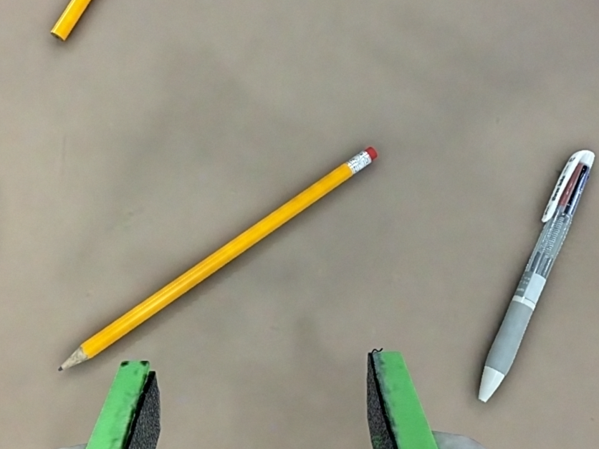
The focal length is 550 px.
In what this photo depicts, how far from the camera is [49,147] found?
0.261 meters

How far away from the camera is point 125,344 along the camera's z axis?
25.4cm

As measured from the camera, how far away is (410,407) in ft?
0.407

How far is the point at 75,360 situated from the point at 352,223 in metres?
0.145

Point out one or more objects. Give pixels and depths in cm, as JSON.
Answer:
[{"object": "yellow writing utensil", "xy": [155, 302], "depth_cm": 25.2}, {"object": "multicolor pen", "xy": [501, 346], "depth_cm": 27.4}]

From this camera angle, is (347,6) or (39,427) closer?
(39,427)

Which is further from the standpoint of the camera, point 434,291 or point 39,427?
point 434,291

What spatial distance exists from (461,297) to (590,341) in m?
0.070

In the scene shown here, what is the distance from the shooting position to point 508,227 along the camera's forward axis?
0.969ft

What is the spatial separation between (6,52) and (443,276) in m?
0.247

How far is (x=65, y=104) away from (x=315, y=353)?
0.567 feet

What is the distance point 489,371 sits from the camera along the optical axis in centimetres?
27.3

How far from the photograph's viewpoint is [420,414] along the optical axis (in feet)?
0.401

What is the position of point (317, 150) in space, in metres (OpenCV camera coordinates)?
(0.009, -0.039, 0.284)

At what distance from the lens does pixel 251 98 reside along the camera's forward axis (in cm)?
28.2

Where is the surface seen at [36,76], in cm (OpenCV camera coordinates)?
(-13.1, -7.4, 26.5)

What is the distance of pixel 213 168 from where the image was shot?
0.273 meters
